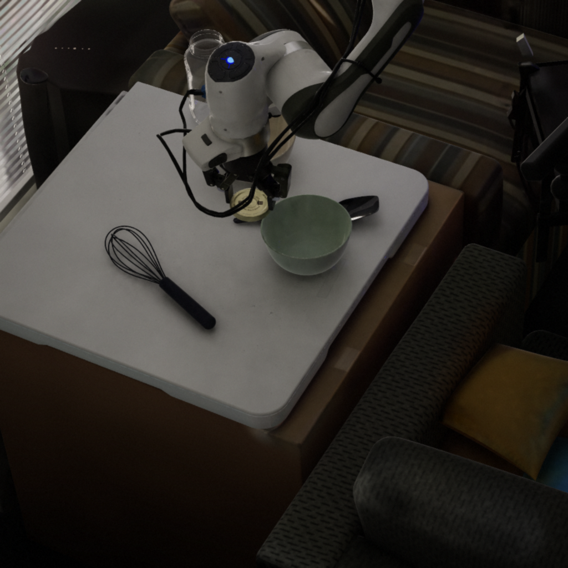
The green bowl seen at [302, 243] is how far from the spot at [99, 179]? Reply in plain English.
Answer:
The 3D distance between the spot at [99, 179] and the green bowl seen at [302, 243] comes to 0.40m.
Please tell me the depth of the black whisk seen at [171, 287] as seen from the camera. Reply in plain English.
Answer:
From the viewpoint of this photo, the black whisk seen at [171, 287] is 2.99m away.
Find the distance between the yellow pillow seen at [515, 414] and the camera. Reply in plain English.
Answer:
The yellow pillow seen at [515, 414] lies at roughly 2.88m from the camera.
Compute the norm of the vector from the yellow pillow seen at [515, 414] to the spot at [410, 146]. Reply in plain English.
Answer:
Going straight from the yellow pillow seen at [515, 414] to the spot at [410, 146] covers 0.64m.
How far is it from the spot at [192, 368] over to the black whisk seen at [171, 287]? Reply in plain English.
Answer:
The direct distance between the spot at [192, 368] and the black whisk seen at [171, 287] works out to 0.16m.
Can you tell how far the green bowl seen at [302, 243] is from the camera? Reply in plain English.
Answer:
The distance between the lens and the green bowl seen at [302, 243] is 3.08m.
